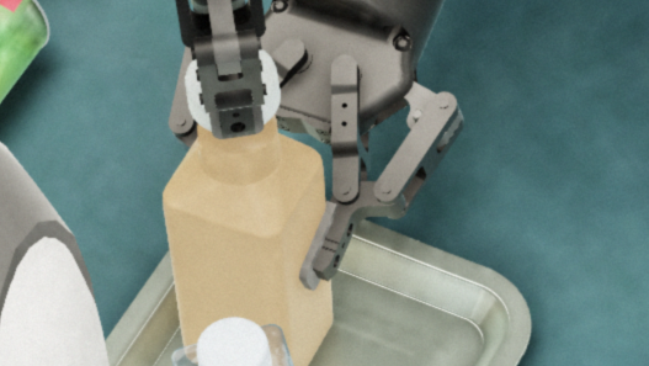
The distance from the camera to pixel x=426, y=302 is 1.27 m.
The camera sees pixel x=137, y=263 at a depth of 1.30 m.
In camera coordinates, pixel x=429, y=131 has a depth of 1.21 m.
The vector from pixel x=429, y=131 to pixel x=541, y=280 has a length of 0.12 m.
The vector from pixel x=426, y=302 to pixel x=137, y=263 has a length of 0.14 m.
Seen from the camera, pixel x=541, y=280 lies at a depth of 1.28 m.
